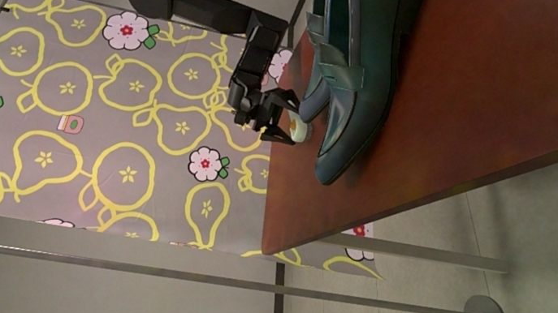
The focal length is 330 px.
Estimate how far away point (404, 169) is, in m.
0.378
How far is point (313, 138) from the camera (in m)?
0.693
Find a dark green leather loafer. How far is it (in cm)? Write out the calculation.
Position in the image: (356, 112)
Edge pixels: (319, 61), (397, 76)
Apparent size = sqrt((397 - 319)^2 + (76 - 61)^2) = 79 px
Actual size: about 10.1 cm
Depth = focal length * actual size / apparent size = 330 * 10.1 / 79 = 42.2 cm
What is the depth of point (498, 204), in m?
1.058
